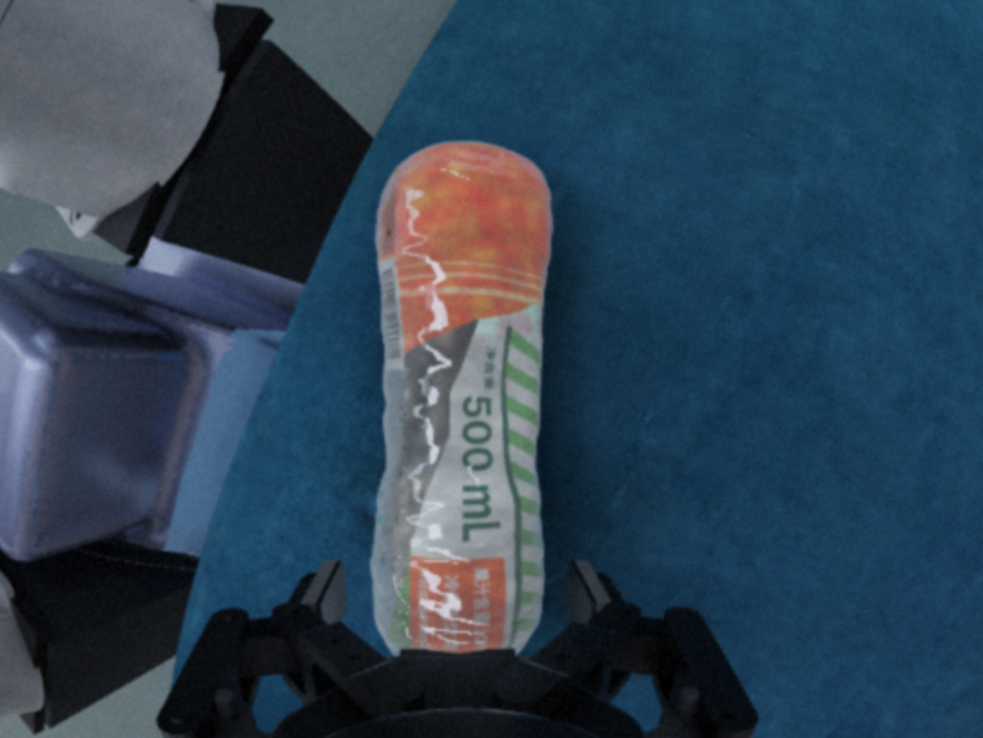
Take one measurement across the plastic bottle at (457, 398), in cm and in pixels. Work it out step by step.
Real size ≈ 5.4 cm
Endpoints: (384, 398), (540, 400)
Size in pixels = sqrt((540 - 384)^2 + (400 - 398)^2) = 156 px
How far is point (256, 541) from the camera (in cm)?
26.3
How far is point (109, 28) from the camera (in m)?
0.164
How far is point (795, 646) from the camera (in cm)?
19.4
